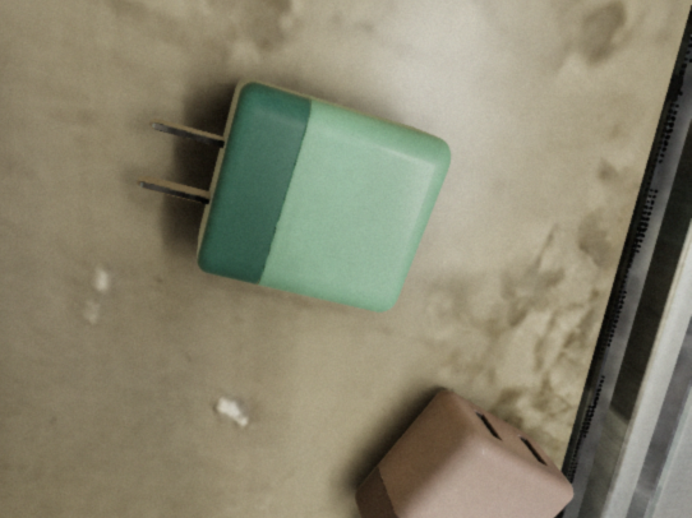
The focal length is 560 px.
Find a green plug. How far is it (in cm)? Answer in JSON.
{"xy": [317, 206], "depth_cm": 11.5}
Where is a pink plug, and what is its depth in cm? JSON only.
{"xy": [416, 516], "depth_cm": 15.0}
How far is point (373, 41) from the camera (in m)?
0.130
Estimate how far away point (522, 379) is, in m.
0.169
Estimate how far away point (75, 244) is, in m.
0.139
